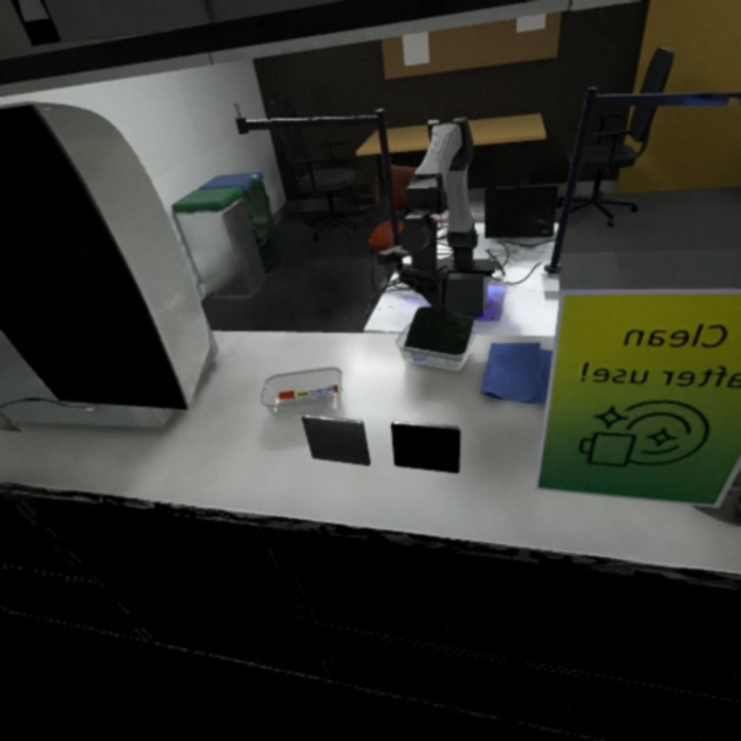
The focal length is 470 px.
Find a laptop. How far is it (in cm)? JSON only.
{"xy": [520, 207], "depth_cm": 184.2}
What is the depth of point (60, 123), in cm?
46.3
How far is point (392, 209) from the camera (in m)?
1.654
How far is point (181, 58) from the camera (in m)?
0.632
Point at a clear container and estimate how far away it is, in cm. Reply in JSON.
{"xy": [284, 384], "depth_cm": 105.5}
